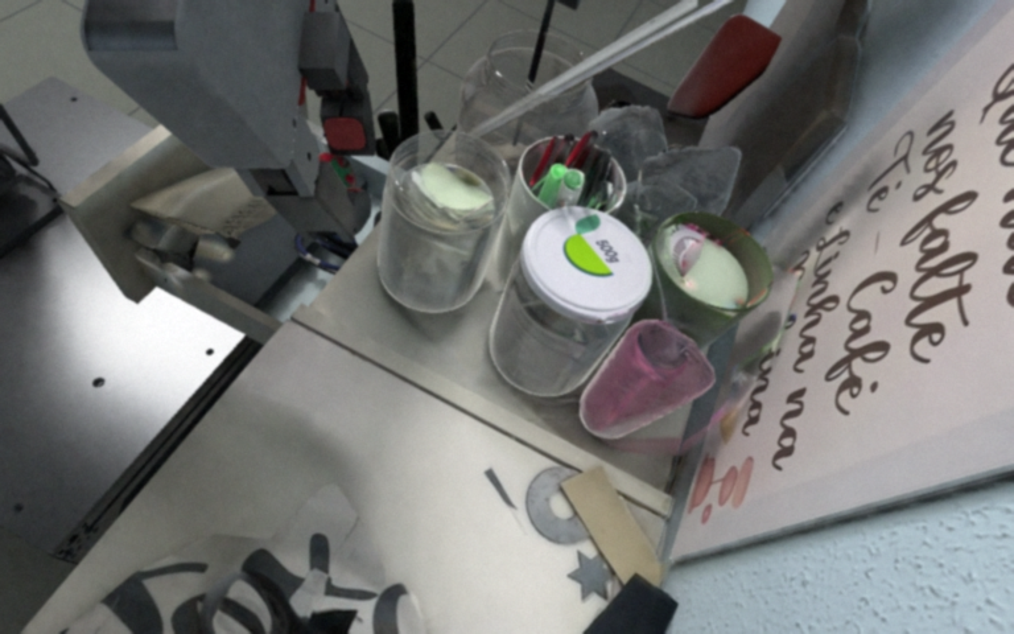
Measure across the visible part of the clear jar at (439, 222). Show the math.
Real size ≈ 13.4 cm
Edges: (421, 311), (459, 132)
Size in the image = √((459 − 421)² + (311 − 132)²) = 183 px
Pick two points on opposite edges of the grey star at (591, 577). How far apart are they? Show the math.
Real size ≈ 2.9 cm
Edges: (584, 599), (599, 553)
Size in the image = √((599 − 584)² + (599 − 553)²) = 48 px
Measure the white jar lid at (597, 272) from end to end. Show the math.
Real size ≈ 8.2 cm
Edges: (528, 230), (644, 300)
Size in the image = √((644 − 528)² + (300 − 230)²) = 135 px
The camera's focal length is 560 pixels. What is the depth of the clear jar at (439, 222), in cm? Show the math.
Depth = focal length × real size / size in the image = 560 × 13.4 / 183 = 41.0 cm
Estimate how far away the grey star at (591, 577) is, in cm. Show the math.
Depth = focal length × real size / size in the image = 560 × 2.9 / 48 = 33.8 cm
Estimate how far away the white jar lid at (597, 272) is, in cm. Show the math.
Depth = focal length × real size / size in the image = 560 × 8.2 / 135 = 34.0 cm
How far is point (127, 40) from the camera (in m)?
0.236
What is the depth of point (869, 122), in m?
0.421
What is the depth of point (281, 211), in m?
0.415
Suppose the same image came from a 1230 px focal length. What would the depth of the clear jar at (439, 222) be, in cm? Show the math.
Depth = focal length × real size / size in the image = 1230 × 13.4 / 183 = 90.1 cm
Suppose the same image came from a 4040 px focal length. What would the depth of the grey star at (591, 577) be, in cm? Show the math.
Depth = focal length × real size / size in the image = 4040 × 2.9 / 48 = 244.1 cm
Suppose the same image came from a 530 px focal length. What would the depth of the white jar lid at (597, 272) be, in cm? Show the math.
Depth = focal length × real size / size in the image = 530 × 8.2 / 135 = 32.2 cm
